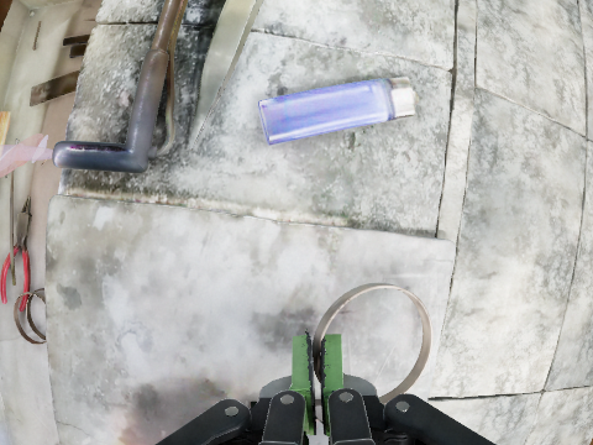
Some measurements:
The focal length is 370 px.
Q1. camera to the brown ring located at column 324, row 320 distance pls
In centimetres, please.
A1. 15.1 cm

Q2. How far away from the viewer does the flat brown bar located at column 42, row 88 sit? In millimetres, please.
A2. 341 mm

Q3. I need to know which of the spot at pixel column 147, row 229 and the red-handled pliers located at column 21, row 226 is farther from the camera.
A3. the red-handled pliers located at column 21, row 226

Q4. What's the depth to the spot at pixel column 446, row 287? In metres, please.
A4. 0.186 m

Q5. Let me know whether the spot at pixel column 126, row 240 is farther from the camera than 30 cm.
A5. no

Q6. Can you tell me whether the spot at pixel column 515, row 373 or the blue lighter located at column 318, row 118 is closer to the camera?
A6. the blue lighter located at column 318, row 118

